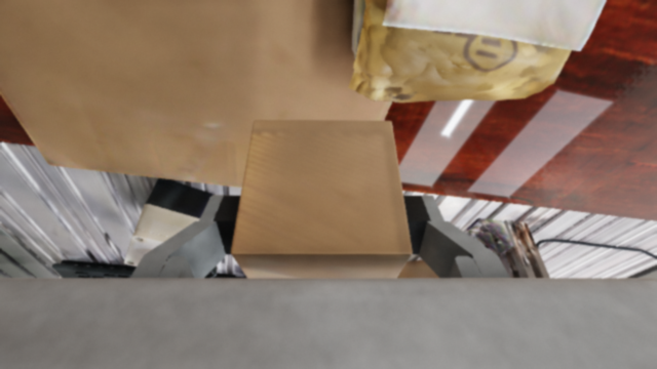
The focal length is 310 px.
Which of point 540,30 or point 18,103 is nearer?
point 540,30

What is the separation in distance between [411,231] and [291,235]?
0.04m

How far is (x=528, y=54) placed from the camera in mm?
164

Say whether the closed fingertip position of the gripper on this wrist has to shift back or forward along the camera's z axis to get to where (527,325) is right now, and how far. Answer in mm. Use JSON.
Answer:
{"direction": "back", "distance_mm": 61}

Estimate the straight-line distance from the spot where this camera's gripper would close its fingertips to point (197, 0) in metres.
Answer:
0.15

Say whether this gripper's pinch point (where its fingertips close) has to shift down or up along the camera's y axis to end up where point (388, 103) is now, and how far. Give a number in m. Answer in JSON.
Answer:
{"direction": "up", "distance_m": 0.072}

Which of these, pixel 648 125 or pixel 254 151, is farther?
pixel 648 125

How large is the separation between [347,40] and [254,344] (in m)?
0.19

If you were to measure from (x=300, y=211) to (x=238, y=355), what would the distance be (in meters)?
0.05

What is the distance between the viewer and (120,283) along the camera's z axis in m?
0.08

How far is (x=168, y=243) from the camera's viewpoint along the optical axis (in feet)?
0.33

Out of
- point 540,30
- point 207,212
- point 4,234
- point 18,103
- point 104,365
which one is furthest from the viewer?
point 4,234

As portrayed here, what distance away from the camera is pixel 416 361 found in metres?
0.06

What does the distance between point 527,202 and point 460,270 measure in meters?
0.33

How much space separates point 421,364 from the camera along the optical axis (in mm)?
64

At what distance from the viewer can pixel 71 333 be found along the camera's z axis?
0.224 feet

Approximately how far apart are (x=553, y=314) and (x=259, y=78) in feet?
0.70

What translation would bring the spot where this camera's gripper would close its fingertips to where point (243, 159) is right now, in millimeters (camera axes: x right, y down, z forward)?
(-76, -32, 160)

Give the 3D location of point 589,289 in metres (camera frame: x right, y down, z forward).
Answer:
(0.065, 0.026, 0.078)

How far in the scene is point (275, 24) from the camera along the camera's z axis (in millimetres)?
197

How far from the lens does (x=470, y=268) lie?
9.3cm

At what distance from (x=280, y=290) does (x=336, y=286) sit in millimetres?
14

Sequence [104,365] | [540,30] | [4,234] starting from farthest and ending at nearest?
1. [4,234]
2. [540,30]
3. [104,365]

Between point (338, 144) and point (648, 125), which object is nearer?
point (338, 144)

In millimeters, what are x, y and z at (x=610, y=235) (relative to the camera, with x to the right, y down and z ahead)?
(383, 69, 426)

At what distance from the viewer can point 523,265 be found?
35.5 centimetres

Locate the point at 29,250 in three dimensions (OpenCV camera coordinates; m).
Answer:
(-0.435, 0.096, 0.457)
